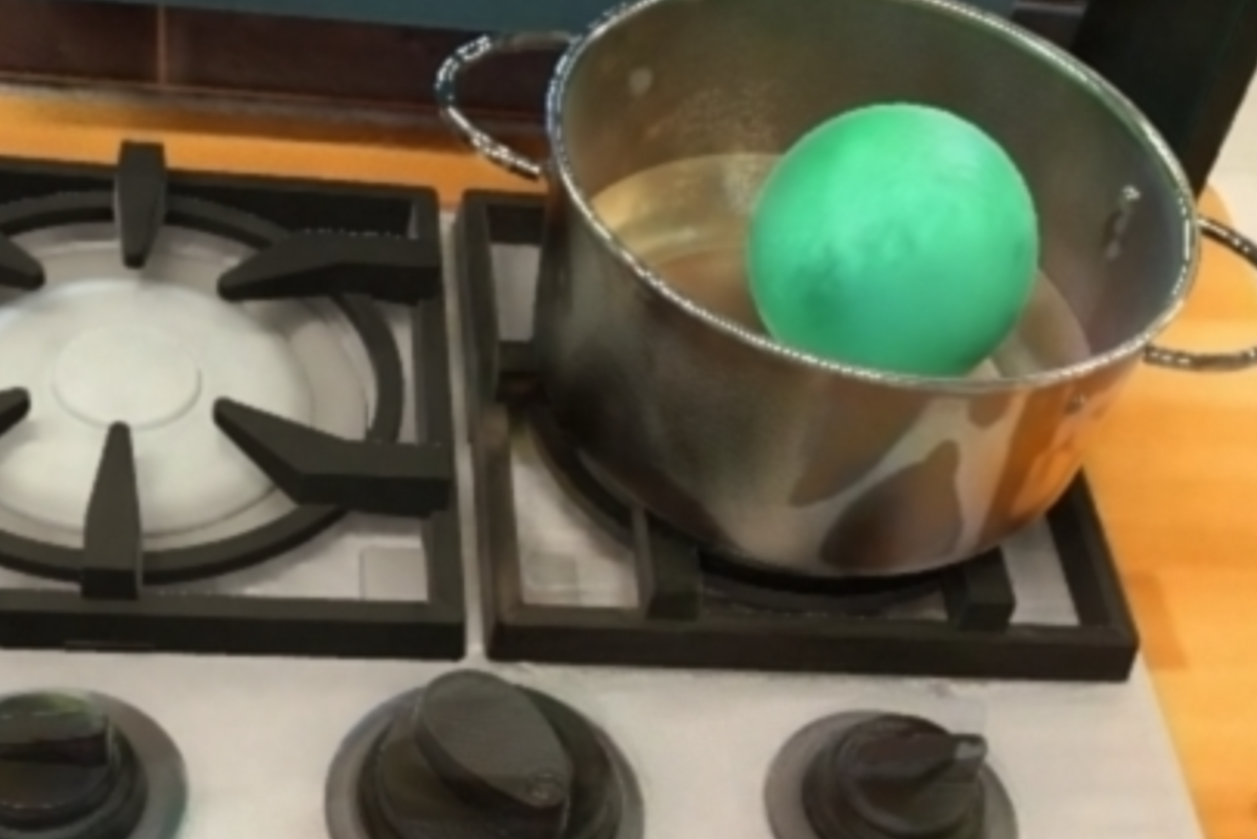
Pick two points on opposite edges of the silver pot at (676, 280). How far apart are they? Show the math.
Physical size ≈ 13.7 cm
Opposite edges: (539, 369), (1157, 133)
Size in pixels = √((1157 - 539)² + (369 - 133)²) = 662 px
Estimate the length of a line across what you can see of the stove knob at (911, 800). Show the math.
Physical size ≈ 3.5 cm
Opposite edges: (802, 800), (983, 800)
Size in pixels = 983 - 802 = 181 px
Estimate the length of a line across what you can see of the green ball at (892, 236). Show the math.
Physical size ≈ 5.9 cm
Opposite edges: (755, 202), (1036, 272)
Size in pixels = √((1036 - 755)² + (272 - 202)²) = 290 px
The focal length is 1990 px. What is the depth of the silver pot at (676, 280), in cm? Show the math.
Depth = focal length · physical size / size in pixels = 1990 · 13.7 / 662 = 41.2 cm
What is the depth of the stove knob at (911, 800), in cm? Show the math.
Depth = focal length · physical size / size in pixels = 1990 · 3.5 / 181 = 38.5 cm
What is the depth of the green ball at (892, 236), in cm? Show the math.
Depth = focal length · physical size / size in pixels = 1990 · 5.9 / 290 = 40.5 cm
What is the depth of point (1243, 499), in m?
0.486
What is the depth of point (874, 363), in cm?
40.1
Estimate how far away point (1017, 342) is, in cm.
44.7
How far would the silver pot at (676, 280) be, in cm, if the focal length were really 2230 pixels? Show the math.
Depth = focal length · physical size / size in pixels = 2230 · 13.7 / 662 = 46.1 cm
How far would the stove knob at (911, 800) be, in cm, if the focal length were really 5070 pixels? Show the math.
Depth = focal length · physical size / size in pixels = 5070 · 3.5 / 181 = 98.0 cm
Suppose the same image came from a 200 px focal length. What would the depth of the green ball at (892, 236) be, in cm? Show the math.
Depth = focal length · physical size / size in pixels = 200 · 5.9 / 290 = 4.1 cm
